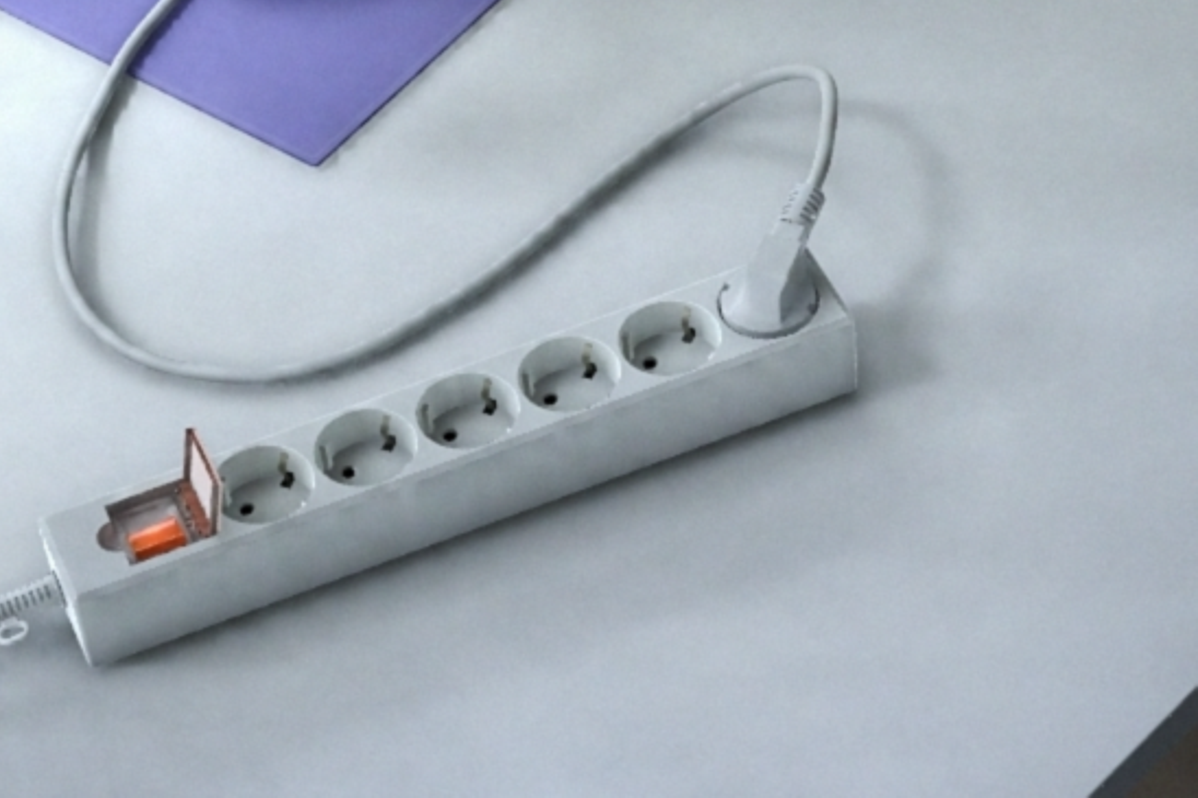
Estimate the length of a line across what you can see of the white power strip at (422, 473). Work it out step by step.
Actual size: about 6.0 cm
Endpoints: (392, 391), (446, 539)
Size in pixels = sqrt((446 - 392)^2 + (539 - 391)^2) = 158 px
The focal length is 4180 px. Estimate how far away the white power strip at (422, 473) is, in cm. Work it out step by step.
Distance = focal length * actual size / size in pixels = 4180 * 6.0 / 158 = 158.7 cm
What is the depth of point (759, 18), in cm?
179.9
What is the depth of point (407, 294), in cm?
170.7
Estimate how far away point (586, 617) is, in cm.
157.4
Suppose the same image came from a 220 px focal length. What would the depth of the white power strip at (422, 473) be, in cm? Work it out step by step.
Distance = focal length * actual size / size in pixels = 220 * 6.0 / 158 = 8.4 cm
